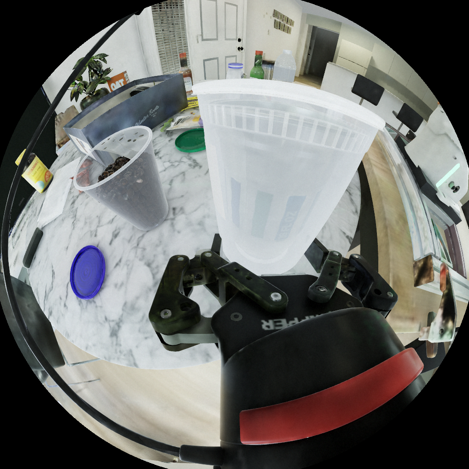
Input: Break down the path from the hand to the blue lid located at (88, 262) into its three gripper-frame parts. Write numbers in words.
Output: left by twenty-six centimetres; down by four centimetres; forward by one centimetre
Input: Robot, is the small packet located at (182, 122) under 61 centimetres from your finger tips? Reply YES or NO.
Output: YES
